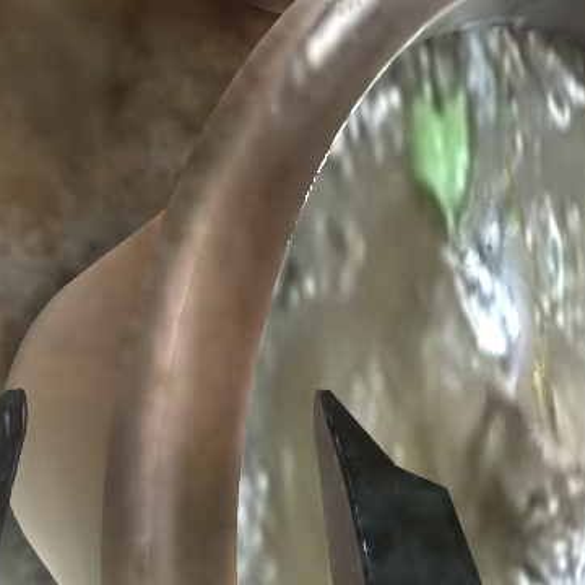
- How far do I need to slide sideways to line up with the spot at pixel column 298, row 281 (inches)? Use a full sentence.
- Taken left-right from the claw, the spot at pixel column 298, row 281 is located 1 in right.
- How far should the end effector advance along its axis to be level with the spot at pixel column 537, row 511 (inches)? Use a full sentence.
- For the fingertips to be even with the spot at pixel column 537, row 511, the arm must advance 2 in.
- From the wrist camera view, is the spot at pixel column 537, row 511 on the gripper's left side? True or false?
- False
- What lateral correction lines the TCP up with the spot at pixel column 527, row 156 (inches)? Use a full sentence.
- Seen from the wrist camera, the spot at pixel column 527, row 156 is offset from the fingertips by 3 in right.
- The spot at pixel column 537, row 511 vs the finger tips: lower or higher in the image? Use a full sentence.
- In the image, the spot at pixel column 537, row 511 appears lower than the finger tips.
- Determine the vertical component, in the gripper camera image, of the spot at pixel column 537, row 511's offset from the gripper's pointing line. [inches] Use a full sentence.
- To bring the jaws onto the spot at pixel column 537, row 511 vertically in the wrist view, the gripper should travel 2 in down.
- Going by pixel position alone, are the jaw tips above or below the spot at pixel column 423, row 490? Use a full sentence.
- The jaw tips appear above the spot at pixel column 423, row 490 in the picture.
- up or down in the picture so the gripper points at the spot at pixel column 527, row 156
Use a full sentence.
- From the wrist cam's viewpoint, getting the tool on the spot at pixel column 527, row 156 means going up.
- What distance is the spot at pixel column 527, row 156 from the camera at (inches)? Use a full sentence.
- From the lens, the spot at pixel column 527, row 156 is about 9 in away.
